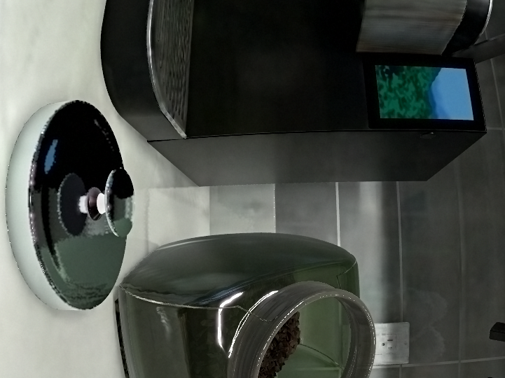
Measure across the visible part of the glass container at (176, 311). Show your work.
Actual size ≈ 19.9 cm
Opposite edges: (121, 359), (373, 320)
Apparent size = sqrt((373 - 121)^2 + (359 - 320)^2) = 255 px
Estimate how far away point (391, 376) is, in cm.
66.8
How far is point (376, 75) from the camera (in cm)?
38.3
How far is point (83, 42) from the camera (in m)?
0.261
